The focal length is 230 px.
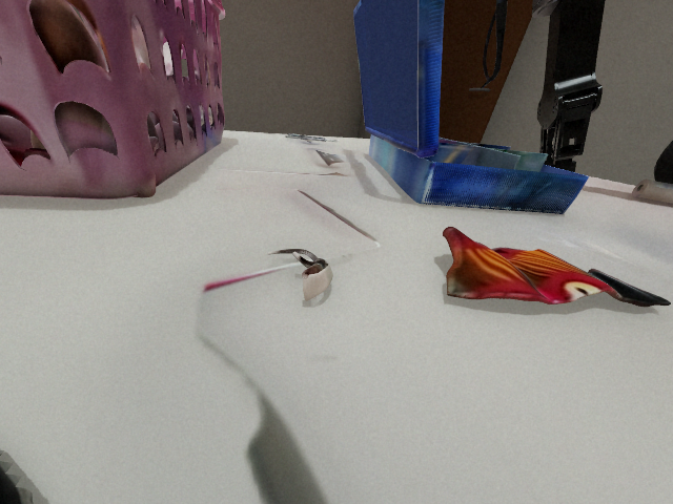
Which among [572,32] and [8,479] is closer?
[8,479]

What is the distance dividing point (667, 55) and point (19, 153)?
231.1 centimetres

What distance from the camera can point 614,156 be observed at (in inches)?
57.79

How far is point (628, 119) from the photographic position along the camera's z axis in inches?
55.37

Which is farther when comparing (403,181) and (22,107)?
(403,181)

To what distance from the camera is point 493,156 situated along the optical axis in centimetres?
18.5

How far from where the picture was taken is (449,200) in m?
0.170

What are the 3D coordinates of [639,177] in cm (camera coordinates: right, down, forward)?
(164.0, -40.0, 140.3)

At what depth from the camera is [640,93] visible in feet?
4.458

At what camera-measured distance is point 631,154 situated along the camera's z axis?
141.6 centimetres

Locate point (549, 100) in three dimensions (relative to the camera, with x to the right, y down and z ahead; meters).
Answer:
(0.200, -0.144, 0.238)

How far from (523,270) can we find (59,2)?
0.202 metres

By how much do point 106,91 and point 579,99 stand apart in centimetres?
32.3

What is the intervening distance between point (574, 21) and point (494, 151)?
0.138 metres

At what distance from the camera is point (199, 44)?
0.612ft

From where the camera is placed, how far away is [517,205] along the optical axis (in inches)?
7.01

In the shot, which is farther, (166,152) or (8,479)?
(166,152)
